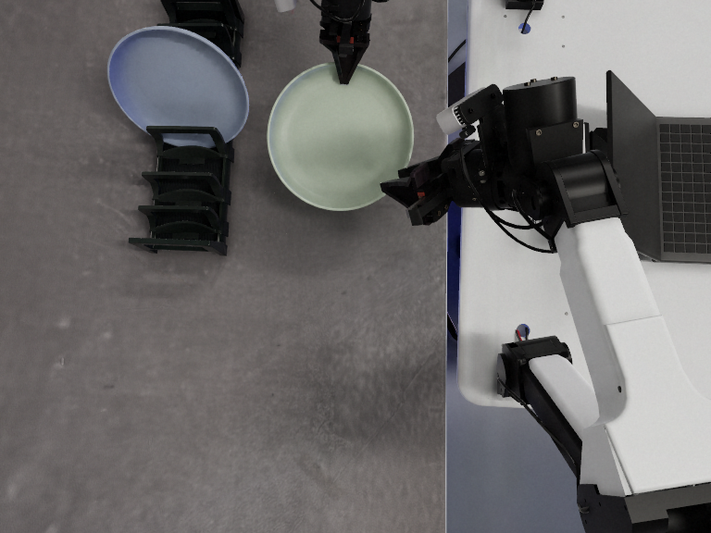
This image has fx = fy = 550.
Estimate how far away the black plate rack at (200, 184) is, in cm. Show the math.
Real span ≈ 18.0 cm
Edge pixels: (177, 250), (186, 126)
Span in pixels = √((186 - 177)² + (250 - 126)²) = 124 px
Distance = focal length × real span / span in pixels = 550 × 18.0 / 124 = 79.8 cm
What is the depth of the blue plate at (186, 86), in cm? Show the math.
Real span ≈ 19.2 cm
Edge pixels: (107, 74), (247, 90)
Span in pixels = √((247 - 107)² + (90 - 74)²) = 141 px
Distance = focal length × real span / span in pixels = 550 × 19.2 / 141 = 74.9 cm
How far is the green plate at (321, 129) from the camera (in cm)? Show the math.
Real span ≈ 19.8 cm
Edge pixels: (293, 194), (385, 76)
Span in pixels = √((385 - 293)² + (194 - 76)²) = 150 px
Distance = focal length × real span / span in pixels = 550 × 19.8 / 150 = 72.6 cm
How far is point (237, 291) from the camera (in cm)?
82.7
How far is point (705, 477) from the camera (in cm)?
34.1
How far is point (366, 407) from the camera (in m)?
0.792
